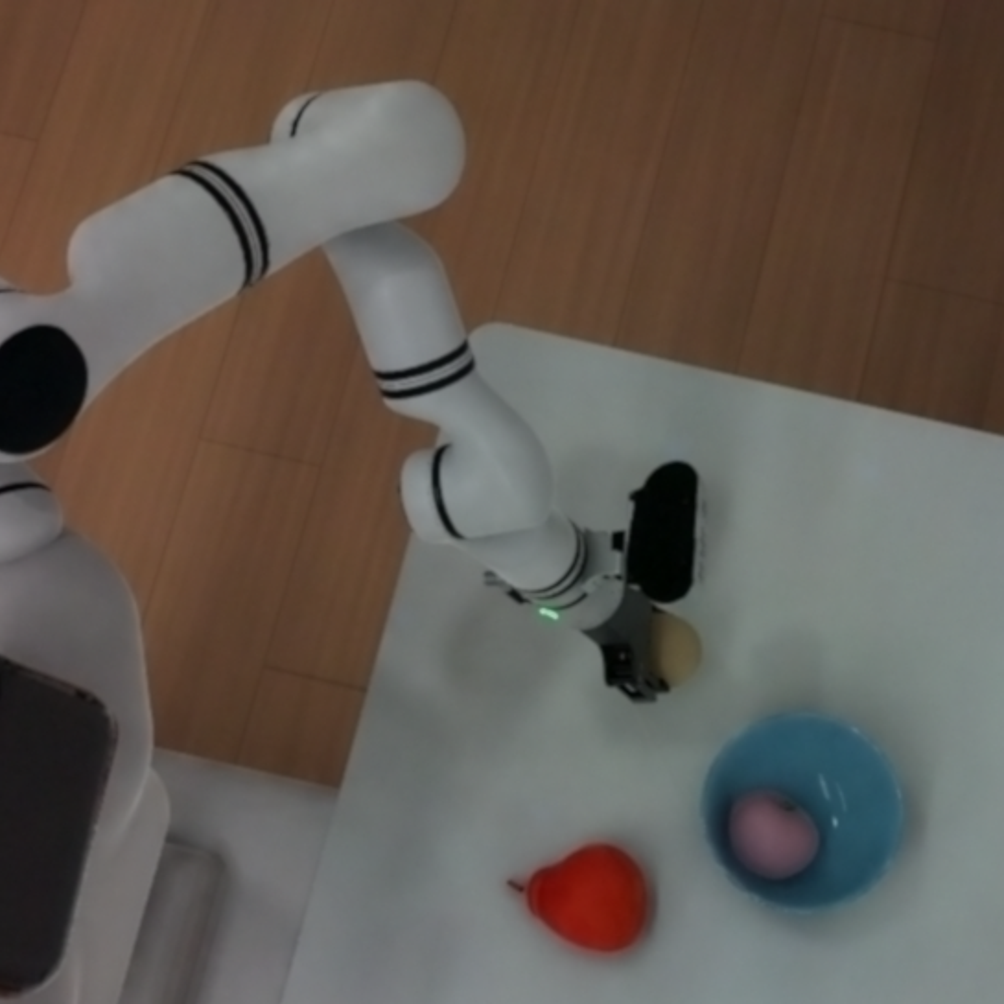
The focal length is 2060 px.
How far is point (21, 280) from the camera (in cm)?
248.5
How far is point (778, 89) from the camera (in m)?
2.567
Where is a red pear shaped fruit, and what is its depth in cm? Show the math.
Location: (614, 918)
Opposite edges: (558, 862), (637, 941)
Span in pixels = sqrt((637 - 558)^2 + (941 - 862)^2) = 112 px
True span: about 8.3 cm
Distance = focal length * true span / span in pixels = 2060 * 8.3 / 112 = 152.7 cm
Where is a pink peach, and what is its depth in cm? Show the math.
Location: (783, 835)
Opposite edges: (737, 800), (804, 867)
Span in pixels = sqrt((804 - 737)^2 + (867 - 800)^2) = 95 px
True span: about 7.1 cm
Distance = focal length * true span / span in pixels = 2060 * 7.1 / 95 = 154.0 cm
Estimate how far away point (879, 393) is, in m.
2.470
